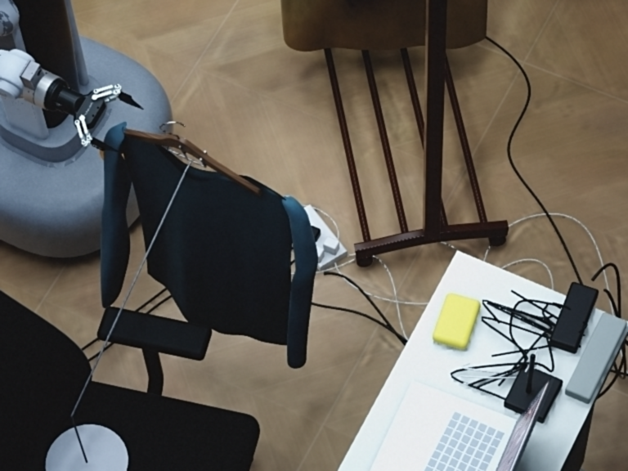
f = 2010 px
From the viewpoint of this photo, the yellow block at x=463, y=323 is 4.1 m away.
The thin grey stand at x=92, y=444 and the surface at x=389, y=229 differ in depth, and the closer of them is the thin grey stand at x=92, y=444.
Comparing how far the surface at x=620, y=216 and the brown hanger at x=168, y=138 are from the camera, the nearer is the brown hanger at x=168, y=138.
